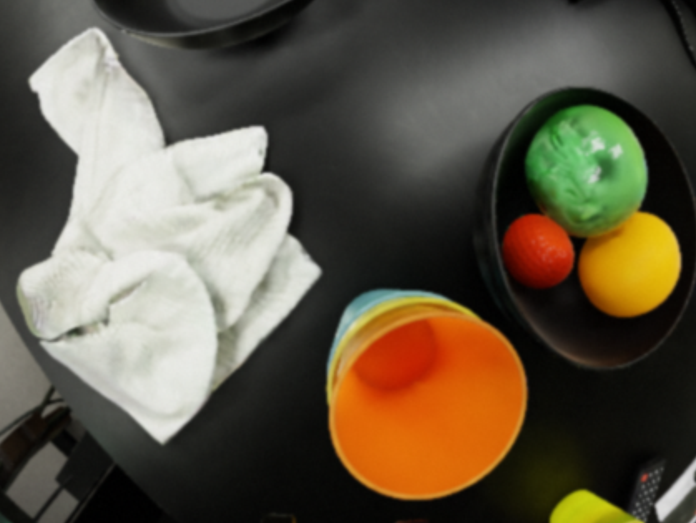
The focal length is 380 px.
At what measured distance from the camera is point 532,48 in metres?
0.248

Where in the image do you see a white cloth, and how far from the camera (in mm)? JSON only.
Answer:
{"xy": [151, 239], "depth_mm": 208}

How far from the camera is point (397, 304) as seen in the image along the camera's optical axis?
0.489ft

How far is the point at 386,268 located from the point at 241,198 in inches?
4.06

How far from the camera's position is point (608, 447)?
0.289 m

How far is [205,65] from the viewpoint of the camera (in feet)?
0.756

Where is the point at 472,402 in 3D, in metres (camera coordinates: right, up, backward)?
(0.059, -0.067, -0.167)

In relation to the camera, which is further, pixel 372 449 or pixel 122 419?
pixel 122 419

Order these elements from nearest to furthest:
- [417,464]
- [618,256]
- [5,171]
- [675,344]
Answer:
[417,464] → [618,256] → [5,171] → [675,344]

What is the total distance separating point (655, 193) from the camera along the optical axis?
217mm

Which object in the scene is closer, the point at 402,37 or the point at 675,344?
the point at 402,37

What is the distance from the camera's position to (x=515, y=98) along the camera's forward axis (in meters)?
0.251

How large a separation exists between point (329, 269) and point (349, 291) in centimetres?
1.9

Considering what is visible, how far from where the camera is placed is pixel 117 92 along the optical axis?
21.5cm

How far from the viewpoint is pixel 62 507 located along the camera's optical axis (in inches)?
38.18

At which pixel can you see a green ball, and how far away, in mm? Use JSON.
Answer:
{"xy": [573, 155], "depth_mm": 175}

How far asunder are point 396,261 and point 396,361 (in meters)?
0.069

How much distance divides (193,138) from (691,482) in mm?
705

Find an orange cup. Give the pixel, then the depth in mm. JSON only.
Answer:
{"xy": [452, 369], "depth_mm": 193}

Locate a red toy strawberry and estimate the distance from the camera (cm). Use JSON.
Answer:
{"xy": [525, 246], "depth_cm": 19.9}

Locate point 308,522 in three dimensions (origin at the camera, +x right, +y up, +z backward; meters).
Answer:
(-0.036, -0.215, -0.266)
